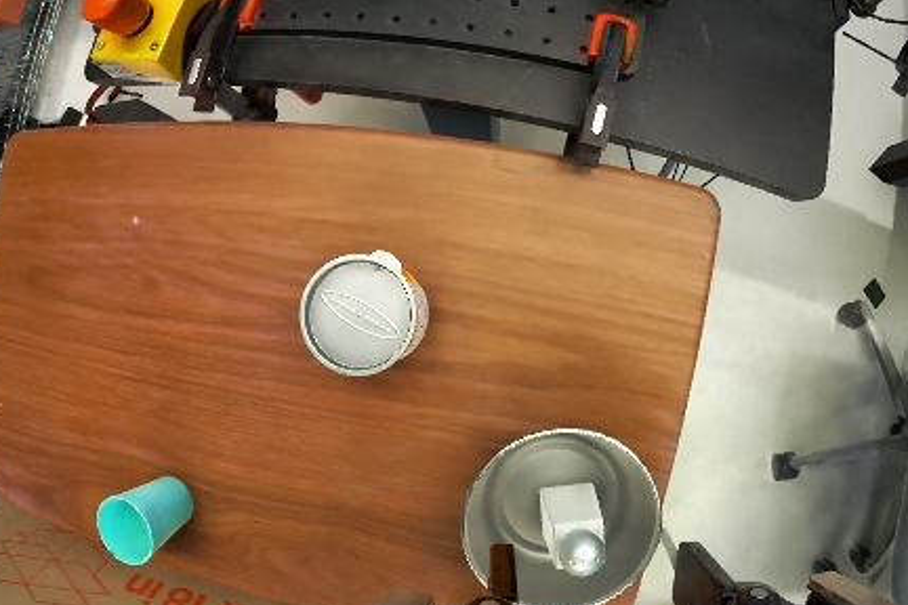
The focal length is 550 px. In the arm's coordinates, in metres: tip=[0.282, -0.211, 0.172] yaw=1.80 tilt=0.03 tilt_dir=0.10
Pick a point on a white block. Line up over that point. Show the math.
White block: pixel (566, 522)
Where the gripper would land: (547, 435)
Gap right in the picture ≈ 0.008 m
Gap up in the picture ≈ -0.038 m
Picture right, in the arm's axes = (cos(yaw), sin(yaw)) = (cos(1.80), sin(1.80)) = (-0.227, 0.974)
Picture up, in the arm's axes = (-sin(yaw), cos(yaw)) = (-0.974, -0.227)
Move = gap right × picture right + gap up × picture up = 0.008 × (-0.227, 0.974) + (-0.038) × (-0.974, -0.227) = (0.035, 0.016) m
Target = tip + move = (0.282, -0.211) + (0.035, 0.016) = (0.317, -0.195) m
Distance to move = √(0.035² + 0.016²) = 0.038 m
Lined up before the move (within 0.02 m)? 0.038 ≥ 0.02, so no
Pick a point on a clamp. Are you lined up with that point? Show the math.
Clamp: pixel (259, 108)
Where the gripper would land: (547, 435)
Gap right in the picture ≈ -0.223 m
Gap up in the picture ≈ 0.241 m
Picture right, in the arm's axes = (cos(yaw), sin(yaw)) = (cos(1.80), sin(1.80)) = (-0.227, 0.974)
Picture up, in the arm's axes = (-sin(yaw), cos(yaw)) = (-0.974, -0.227)
Move = gap right × picture right + gap up × picture up = -0.223 × (-0.227, 0.974) + 0.241 × (-0.974, -0.227) = (-0.184, -0.272) m
Target = tip + move = (0.282, -0.211) + (-0.184, -0.272) = (0.098, -0.483) m
Distance to move = √((-0.184)² + (-0.272)²) = 0.328 m
Lined up (within 0.02 m)? 0.328 ≥ 0.02, so no
